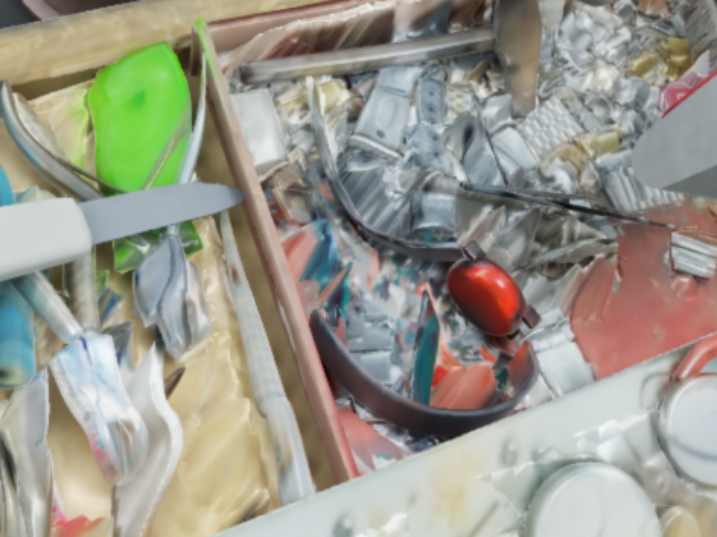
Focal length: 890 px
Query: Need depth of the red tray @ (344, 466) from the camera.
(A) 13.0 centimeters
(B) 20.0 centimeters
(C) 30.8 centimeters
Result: C
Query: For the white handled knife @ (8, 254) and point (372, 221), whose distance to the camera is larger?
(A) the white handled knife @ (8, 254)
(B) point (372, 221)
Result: B
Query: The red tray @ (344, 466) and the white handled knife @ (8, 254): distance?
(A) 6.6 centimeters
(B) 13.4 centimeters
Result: B
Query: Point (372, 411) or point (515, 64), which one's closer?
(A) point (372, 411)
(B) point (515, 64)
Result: A
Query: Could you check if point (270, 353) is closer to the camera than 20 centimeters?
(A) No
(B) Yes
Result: A
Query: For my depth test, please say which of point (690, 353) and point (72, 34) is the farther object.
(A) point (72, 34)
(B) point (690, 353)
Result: A
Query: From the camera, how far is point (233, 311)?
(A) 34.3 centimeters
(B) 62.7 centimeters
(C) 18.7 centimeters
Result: A
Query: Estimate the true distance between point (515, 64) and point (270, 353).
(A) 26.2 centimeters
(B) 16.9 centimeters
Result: B
